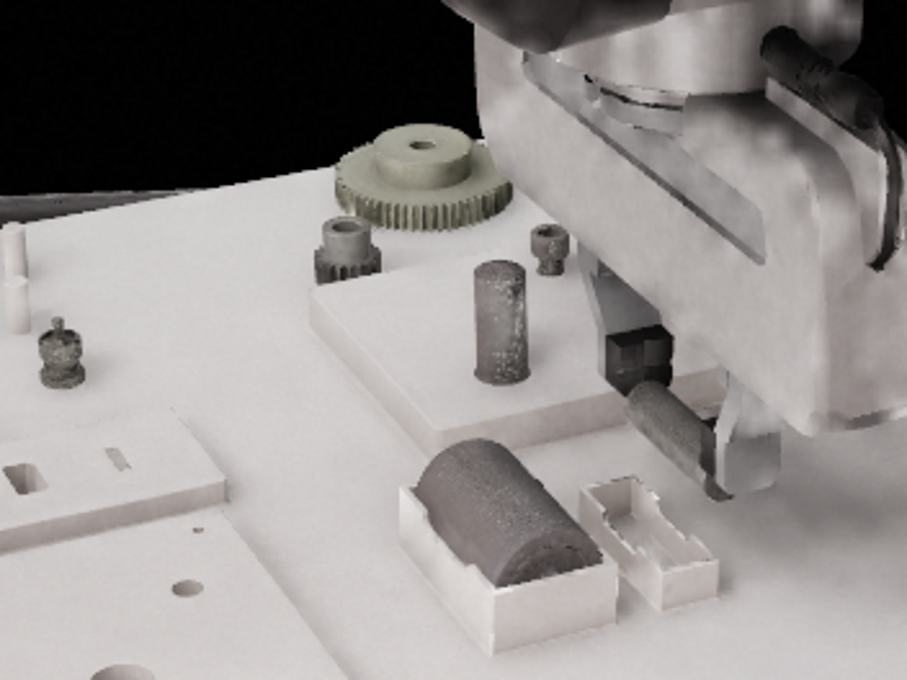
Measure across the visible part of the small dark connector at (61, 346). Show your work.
Real size ≈ 2.3 cm
Endpoints: (61, 317), (61, 388)
Size in pixels = 388 − 317 = 71 px
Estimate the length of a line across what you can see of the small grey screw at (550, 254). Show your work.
Real size ≈ 1.7 cm
Endpoints: (550, 224), (550, 277)
Size in pixels = 277 − 224 = 53 px
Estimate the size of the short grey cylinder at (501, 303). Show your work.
Real size ≈ 3.9 cm
Endpoints: (501, 260), (501, 385)
Size in pixels = 385 − 260 = 125 px
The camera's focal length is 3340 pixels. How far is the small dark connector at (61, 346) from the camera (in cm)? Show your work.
Depth = focal length × real size ÷ size in pixels = 3340 × 2.3 ÷ 71 = 108.2 cm
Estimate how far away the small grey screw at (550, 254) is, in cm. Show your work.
Depth = focal length × real size ÷ size in pixels = 3340 × 1.7 ÷ 53 = 107.1 cm
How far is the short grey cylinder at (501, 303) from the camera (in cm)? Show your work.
Depth = focal length × real size ÷ size in pixels = 3340 × 3.9 ÷ 125 = 104.2 cm
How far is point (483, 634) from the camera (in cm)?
92.3
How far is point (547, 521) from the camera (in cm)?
91.9
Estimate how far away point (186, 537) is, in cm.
95.7
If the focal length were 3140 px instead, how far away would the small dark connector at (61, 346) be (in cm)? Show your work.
Depth = focal length × real size ÷ size in pixels = 3140 × 2.3 ÷ 71 = 101.7 cm
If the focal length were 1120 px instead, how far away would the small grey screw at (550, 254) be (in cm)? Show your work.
Depth = focal length × real size ÷ size in pixels = 1120 × 1.7 ÷ 53 = 35.9 cm
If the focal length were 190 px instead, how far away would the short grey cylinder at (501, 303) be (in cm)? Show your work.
Depth = focal length × real size ÷ size in pixels = 190 × 3.9 ÷ 125 = 5.9 cm
